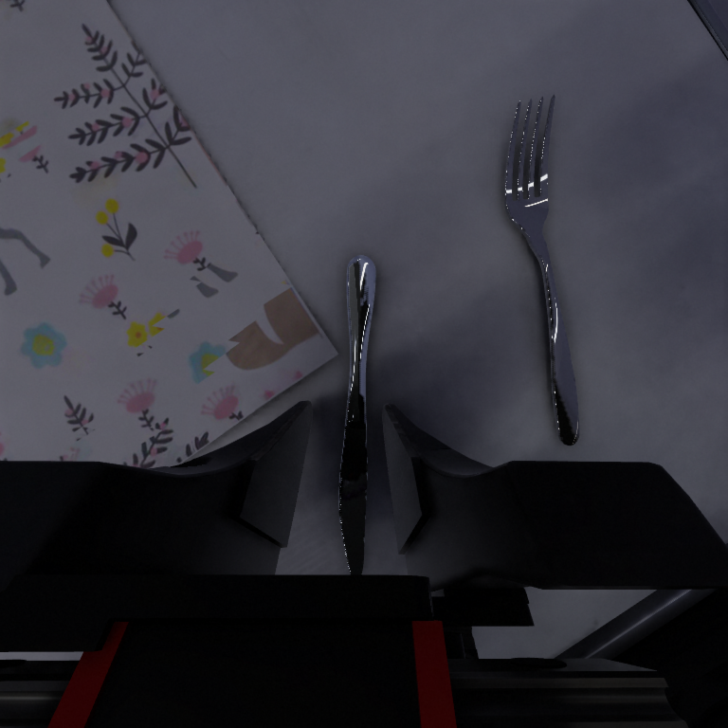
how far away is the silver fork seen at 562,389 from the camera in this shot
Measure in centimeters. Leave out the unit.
15.5
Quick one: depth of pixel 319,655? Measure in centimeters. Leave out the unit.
2.3
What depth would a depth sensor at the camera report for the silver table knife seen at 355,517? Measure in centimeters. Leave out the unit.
15.7
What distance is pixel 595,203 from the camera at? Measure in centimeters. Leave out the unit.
16.4
